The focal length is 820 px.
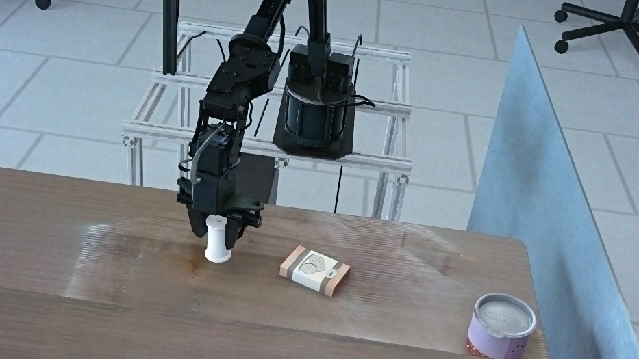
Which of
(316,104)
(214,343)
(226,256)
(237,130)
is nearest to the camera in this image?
(214,343)

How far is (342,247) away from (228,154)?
10.75 inches

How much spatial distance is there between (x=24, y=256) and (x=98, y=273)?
3.65 inches

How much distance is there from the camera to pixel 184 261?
99.2cm

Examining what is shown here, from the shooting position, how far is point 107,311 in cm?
71.6

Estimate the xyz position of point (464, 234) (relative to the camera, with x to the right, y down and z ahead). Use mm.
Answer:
(196, 74, 1100)

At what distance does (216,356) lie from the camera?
68.6cm

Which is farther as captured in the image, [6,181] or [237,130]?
[6,181]

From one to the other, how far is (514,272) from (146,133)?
592 mm

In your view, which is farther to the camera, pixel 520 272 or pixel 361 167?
pixel 361 167

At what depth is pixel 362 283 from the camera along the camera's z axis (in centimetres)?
99.4

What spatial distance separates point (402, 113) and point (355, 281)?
481 millimetres

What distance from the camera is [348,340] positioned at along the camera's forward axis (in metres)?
0.718

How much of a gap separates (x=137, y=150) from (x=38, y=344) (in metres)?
0.662

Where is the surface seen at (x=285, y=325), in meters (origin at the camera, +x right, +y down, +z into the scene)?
(-0.039, 0.165, 0.920)

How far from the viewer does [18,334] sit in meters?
0.683

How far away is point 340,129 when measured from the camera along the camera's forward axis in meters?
1.244

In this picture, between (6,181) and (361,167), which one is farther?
(361,167)

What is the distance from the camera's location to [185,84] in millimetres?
1405

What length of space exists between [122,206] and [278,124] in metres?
0.322

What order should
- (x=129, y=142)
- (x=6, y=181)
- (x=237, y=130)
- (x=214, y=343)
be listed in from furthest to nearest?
1. (x=129, y=142)
2. (x=6, y=181)
3. (x=237, y=130)
4. (x=214, y=343)

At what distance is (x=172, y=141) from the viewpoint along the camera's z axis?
125.8 cm

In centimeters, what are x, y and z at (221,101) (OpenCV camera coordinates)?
(-9.9, -7.9, 82.4)
